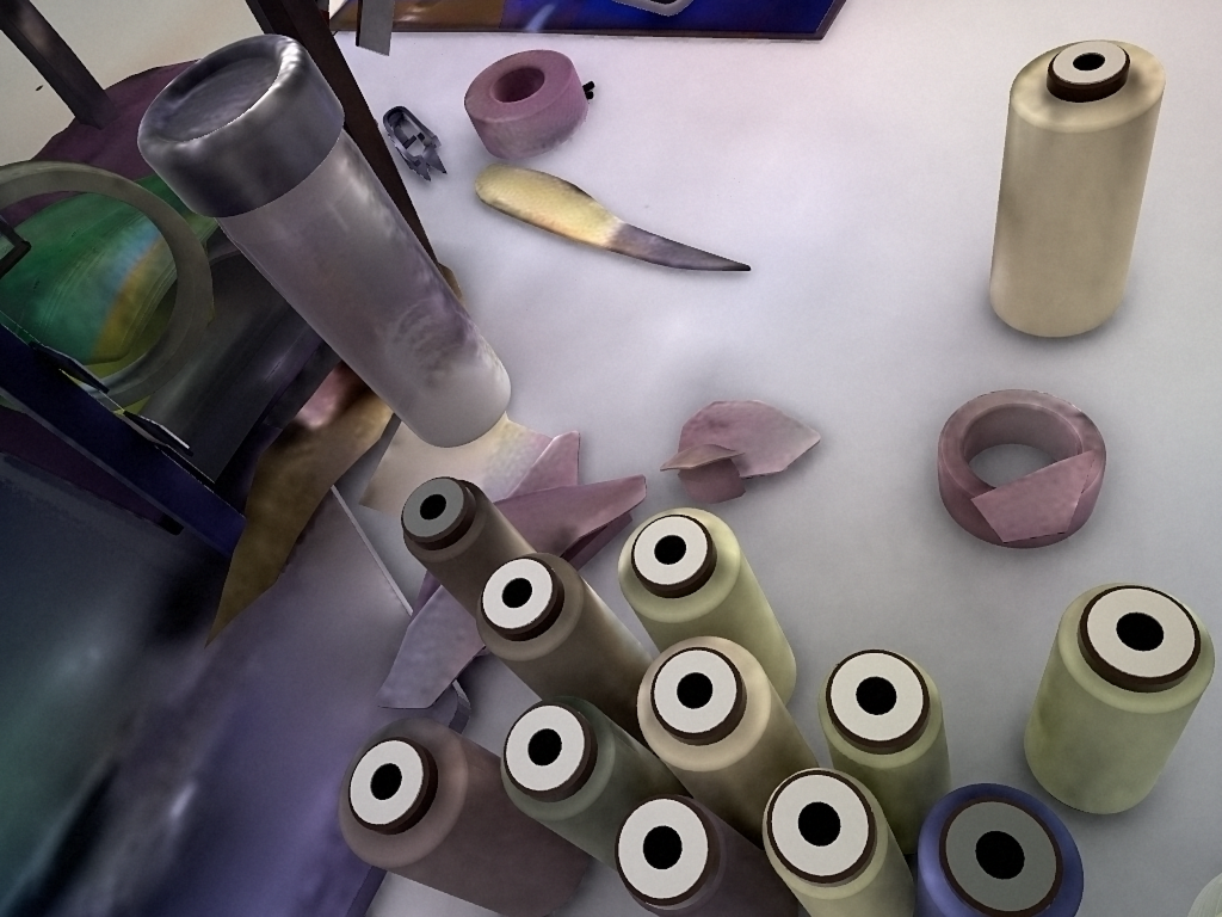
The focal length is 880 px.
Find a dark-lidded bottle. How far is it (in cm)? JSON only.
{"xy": [338, 239], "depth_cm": 36.9}
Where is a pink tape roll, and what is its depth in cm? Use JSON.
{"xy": [516, 109], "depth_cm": 60.2}
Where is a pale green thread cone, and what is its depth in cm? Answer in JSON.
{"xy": [1158, 660], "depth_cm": 21.8}
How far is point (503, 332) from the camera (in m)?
0.54
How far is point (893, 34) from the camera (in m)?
0.57
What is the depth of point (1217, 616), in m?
0.33
